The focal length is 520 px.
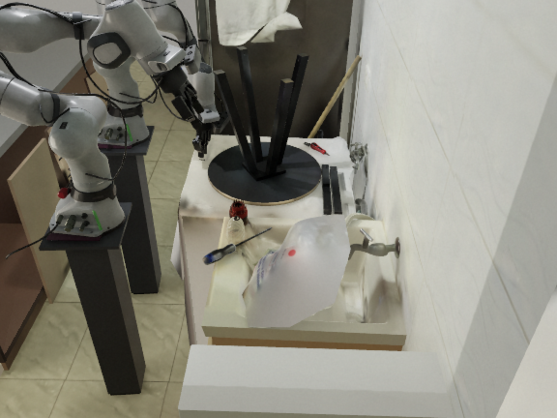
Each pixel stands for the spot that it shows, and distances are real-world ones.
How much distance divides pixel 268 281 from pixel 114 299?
2.403 feet

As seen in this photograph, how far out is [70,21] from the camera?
133.0 centimetres

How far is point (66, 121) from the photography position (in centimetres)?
139.4

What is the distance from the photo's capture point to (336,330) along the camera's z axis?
1262 mm

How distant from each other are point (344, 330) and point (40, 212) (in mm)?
1666

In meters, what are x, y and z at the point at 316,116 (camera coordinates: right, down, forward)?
(0.182, -0.440, 2.460)

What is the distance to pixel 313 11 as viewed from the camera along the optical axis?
2.163m

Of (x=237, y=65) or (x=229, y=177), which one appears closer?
(x=229, y=177)

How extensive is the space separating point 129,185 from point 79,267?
0.564 metres

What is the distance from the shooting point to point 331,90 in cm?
237.8

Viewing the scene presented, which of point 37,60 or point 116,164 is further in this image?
point 37,60

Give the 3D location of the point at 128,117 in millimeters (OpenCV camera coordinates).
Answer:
(-584, -355, 2029)

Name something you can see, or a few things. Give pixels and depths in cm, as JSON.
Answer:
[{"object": "black round table", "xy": [287, 179], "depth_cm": 191.1}, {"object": "metal tap", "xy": [375, 248], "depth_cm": 136.6}, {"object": "black cross bar", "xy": [324, 170], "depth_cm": 193.9}, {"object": "plumbing fixture", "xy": [355, 156], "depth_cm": 192.9}, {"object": "white plastic bag", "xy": [306, 283], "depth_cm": 126.0}, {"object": "long screwdriver", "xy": [215, 254], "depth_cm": 142.7}]

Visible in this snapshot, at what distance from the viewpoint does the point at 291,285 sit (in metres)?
1.270

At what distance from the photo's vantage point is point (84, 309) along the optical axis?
1819mm

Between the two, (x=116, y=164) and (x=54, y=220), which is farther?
(x=116, y=164)

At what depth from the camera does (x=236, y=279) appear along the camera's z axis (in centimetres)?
139.7

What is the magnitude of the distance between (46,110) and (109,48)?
324 millimetres
